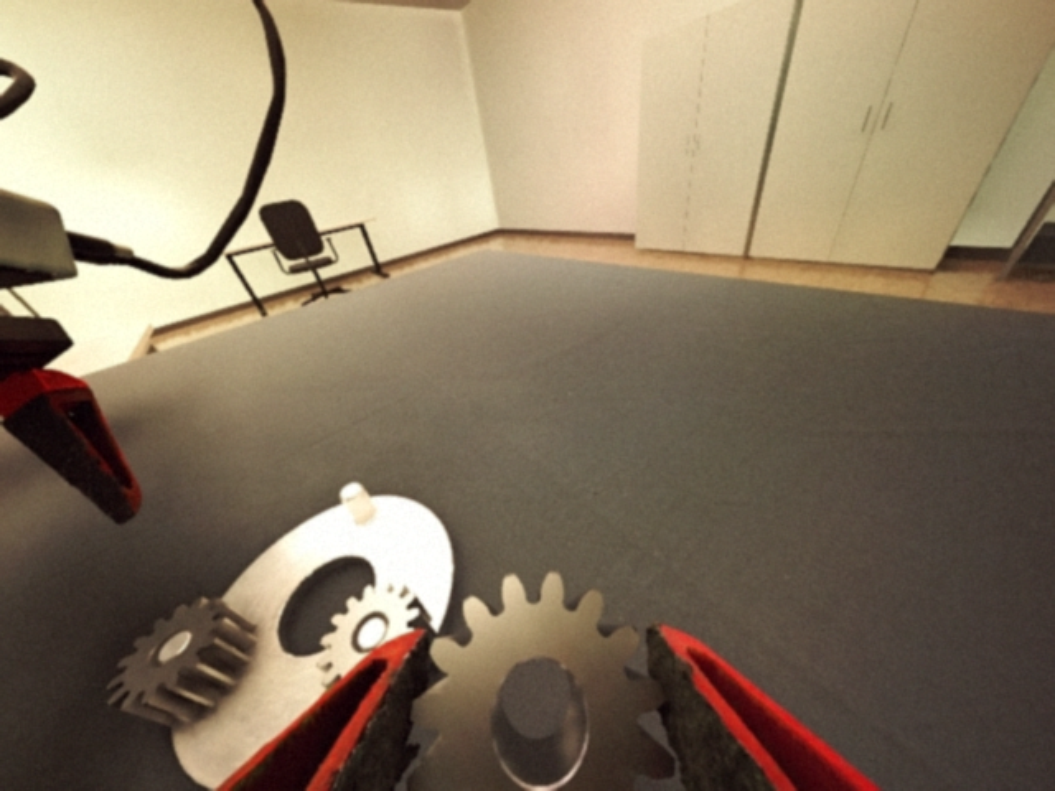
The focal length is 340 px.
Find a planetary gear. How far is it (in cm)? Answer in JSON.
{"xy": [200, 671], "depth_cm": 14.4}
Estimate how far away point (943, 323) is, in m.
0.323
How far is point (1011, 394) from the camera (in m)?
0.240
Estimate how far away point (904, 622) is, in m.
0.146
